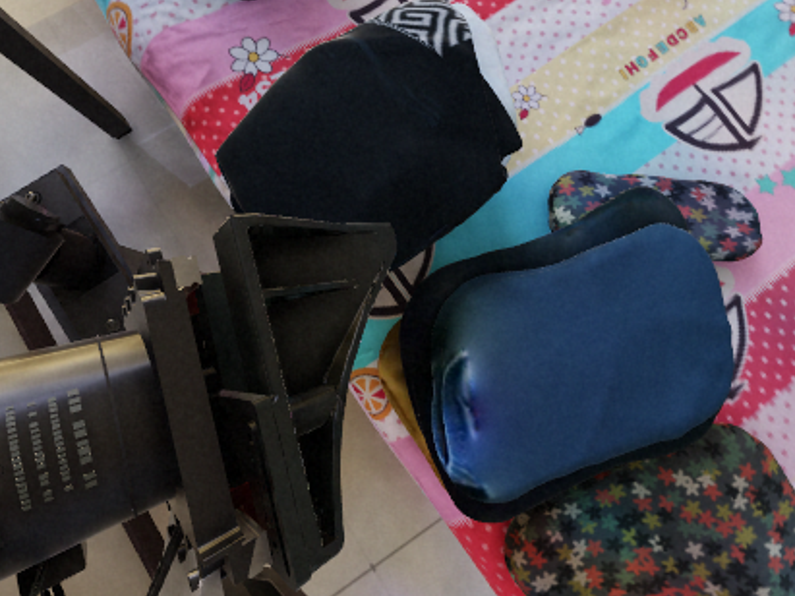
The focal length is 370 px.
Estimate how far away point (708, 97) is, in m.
0.496
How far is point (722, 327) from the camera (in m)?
0.345
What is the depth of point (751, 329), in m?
0.455
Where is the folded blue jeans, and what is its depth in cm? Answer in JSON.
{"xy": [517, 364], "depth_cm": 32.6}
